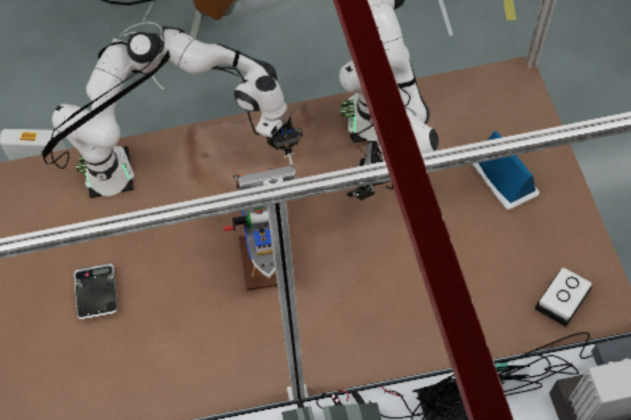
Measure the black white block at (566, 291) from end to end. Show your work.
True span ≈ 17.4 cm
Edges: (550, 317), (578, 275)
Span in the image = √((578 − 550)² + (317 − 275)²) = 50 px
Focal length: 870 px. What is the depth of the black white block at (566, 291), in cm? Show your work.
Depth = focal length × true span ÷ span in the image = 870 × 17.4 ÷ 50 = 302.8 cm
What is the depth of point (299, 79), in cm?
442.5
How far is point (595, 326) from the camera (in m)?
2.912
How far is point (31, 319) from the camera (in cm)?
309.8
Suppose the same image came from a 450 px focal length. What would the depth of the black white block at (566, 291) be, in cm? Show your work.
Depth = focal length × true span ÷ span in the image = 450 × 17.4 ÷ 50 = 156.6 cm
